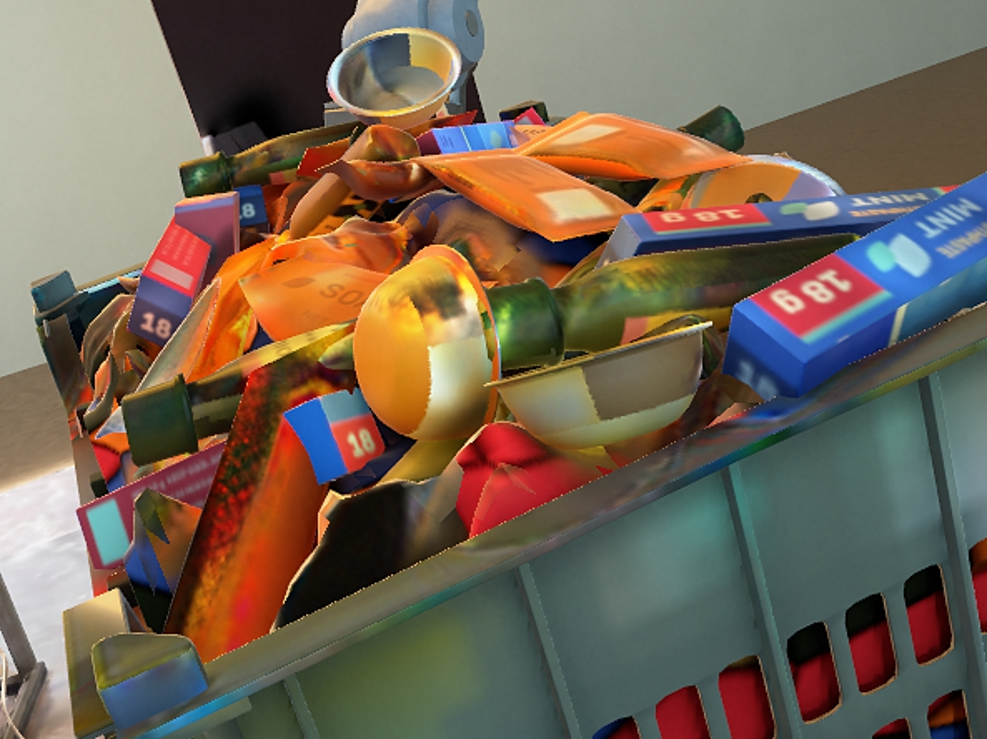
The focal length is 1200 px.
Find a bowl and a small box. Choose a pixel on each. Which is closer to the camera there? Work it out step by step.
Bowl: at (654, 376), depth: about 26.1 cm
Small box: at (162, 317), depth: about 44.2 cm
Compare the depths: 26.1 < 44.2
Answer: bowl
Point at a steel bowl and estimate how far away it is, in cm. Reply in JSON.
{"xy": [398, 80], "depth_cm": 52.9}
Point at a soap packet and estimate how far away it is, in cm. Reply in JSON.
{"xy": [585, 205], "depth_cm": 39.1}
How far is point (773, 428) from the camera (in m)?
0.267
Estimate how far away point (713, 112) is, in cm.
45.8
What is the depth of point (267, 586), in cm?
31.7
